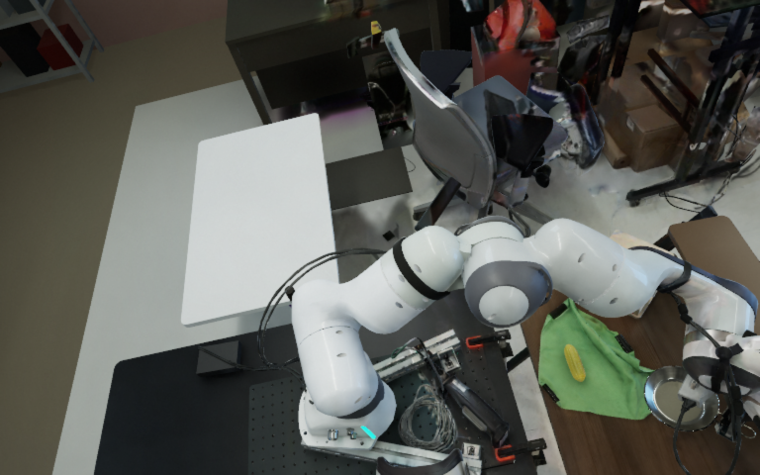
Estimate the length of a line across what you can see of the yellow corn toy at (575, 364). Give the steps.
Physical size ≈ 9.2 cm
Edge pixels: (567, 344), (582, 381)
Size in the image = sqrt((582 - 567)^2 + (381 - 344)^2) = 40 px
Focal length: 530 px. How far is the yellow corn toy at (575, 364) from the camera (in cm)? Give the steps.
Distance from the camera = focal length * physical size / size in the image = 530 * 9.2 / 40 = 121.9 cm
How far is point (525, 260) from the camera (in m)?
0.76
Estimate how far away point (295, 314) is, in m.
0.94
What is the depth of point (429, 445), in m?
1.17
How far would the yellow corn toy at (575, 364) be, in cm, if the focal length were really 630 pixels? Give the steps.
Distance from the camera = focal length * physical size / size in the image = 630 * 9.2 / 40 = 144.9 cm
